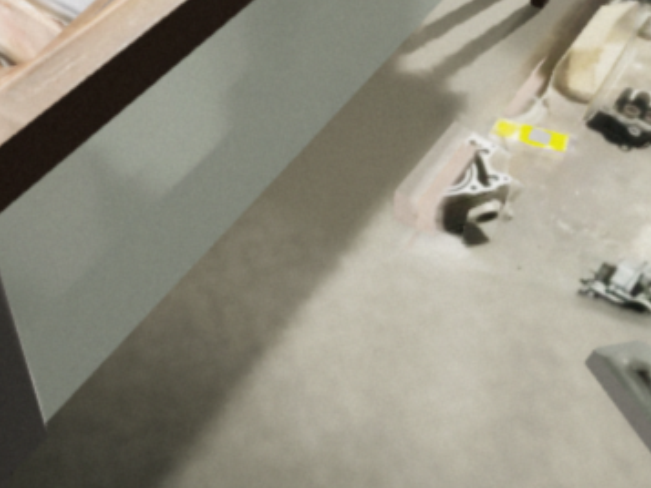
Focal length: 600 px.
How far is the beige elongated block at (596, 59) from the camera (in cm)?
108.5
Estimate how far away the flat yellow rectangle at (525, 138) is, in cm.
98.2
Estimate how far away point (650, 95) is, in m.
1.036
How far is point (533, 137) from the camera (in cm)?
101.6
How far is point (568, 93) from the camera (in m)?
1.027
